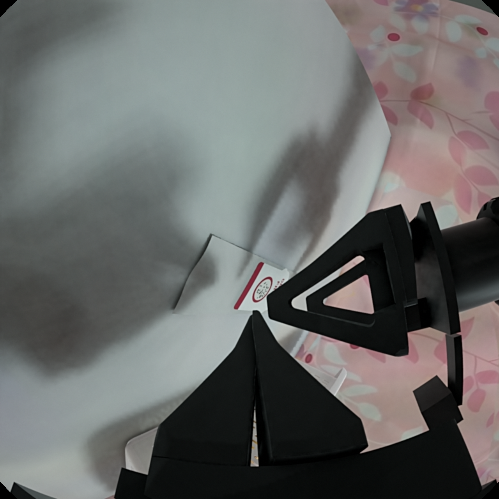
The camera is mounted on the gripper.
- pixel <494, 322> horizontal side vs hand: right
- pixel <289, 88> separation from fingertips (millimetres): 123
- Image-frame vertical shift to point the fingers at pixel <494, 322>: down
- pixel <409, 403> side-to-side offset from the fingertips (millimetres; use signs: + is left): -277
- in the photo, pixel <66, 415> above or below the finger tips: below
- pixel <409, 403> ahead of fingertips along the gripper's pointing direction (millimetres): 50
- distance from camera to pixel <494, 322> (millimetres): 200
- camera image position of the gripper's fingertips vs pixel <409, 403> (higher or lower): higher
